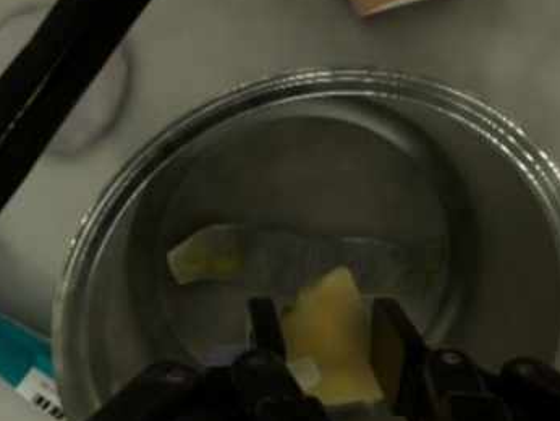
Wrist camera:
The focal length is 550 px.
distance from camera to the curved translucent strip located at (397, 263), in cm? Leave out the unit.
25.0
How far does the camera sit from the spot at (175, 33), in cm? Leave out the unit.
22.3
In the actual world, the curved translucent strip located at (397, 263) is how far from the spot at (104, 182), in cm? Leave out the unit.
13.7
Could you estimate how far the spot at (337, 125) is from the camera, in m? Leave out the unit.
0.234
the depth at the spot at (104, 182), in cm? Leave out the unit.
23.5
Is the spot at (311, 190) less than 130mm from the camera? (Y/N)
N
